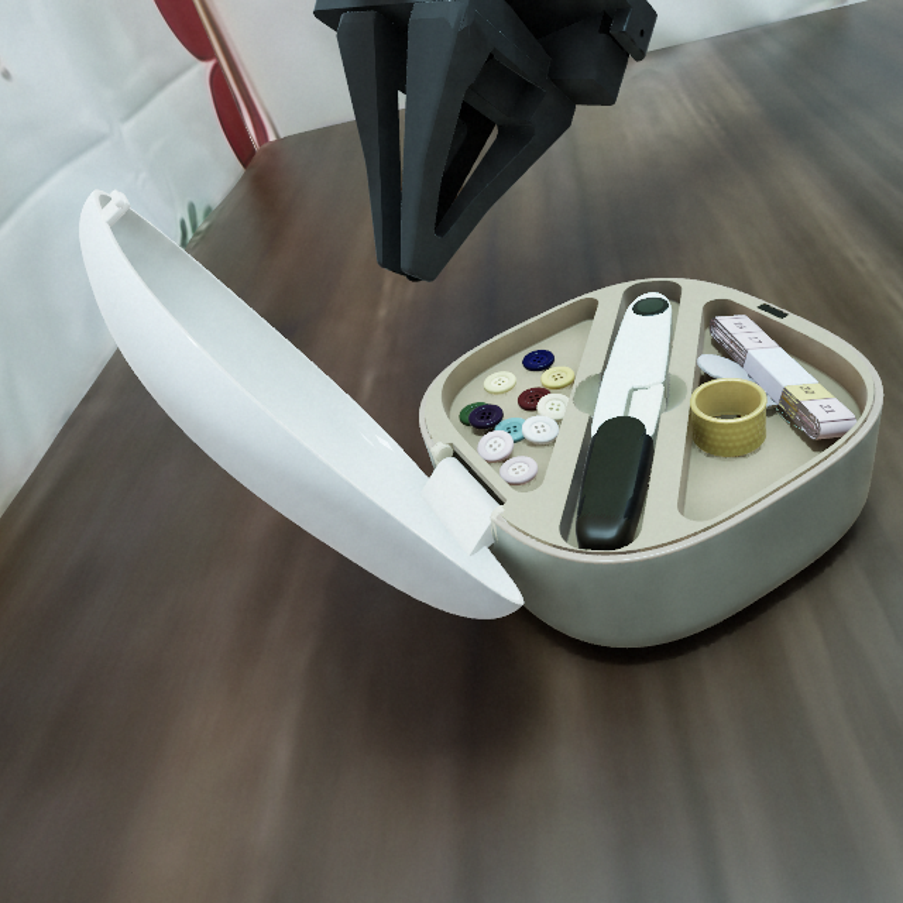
Looking at the picture, what's the actual width of the yellow ring thimble?
Answer:
2cm
